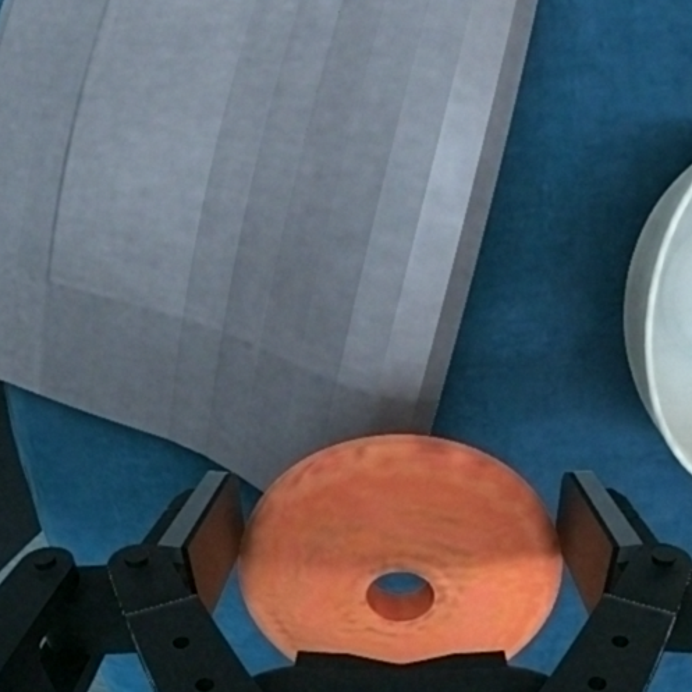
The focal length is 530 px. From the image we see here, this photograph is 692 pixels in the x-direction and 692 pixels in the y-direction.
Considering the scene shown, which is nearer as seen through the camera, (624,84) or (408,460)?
(408,460)

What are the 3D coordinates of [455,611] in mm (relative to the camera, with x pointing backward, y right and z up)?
(-127, 27, -71)

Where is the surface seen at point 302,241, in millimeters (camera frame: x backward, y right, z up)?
(-160, -13, 32)

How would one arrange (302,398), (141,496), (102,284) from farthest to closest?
(141,496), (102,284), (302,398)

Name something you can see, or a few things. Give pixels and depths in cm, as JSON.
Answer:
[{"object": "orange disc", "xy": [485, 578], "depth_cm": 12.4}]

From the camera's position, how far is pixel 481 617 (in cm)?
12.7

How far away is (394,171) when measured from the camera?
0.141 m

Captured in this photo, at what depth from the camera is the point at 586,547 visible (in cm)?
10.4

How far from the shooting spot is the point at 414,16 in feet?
0.431

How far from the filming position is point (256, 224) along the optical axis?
0.555 ft

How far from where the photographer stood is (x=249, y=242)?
0.171m

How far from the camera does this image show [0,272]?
19.0 cm

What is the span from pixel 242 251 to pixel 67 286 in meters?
0.077

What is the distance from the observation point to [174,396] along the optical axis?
0.194 meters

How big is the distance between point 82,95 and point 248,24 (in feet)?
0.227

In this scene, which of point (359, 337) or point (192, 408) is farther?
point (192, 408)

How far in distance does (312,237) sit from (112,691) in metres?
0.287

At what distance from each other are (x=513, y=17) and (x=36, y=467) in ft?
0.847
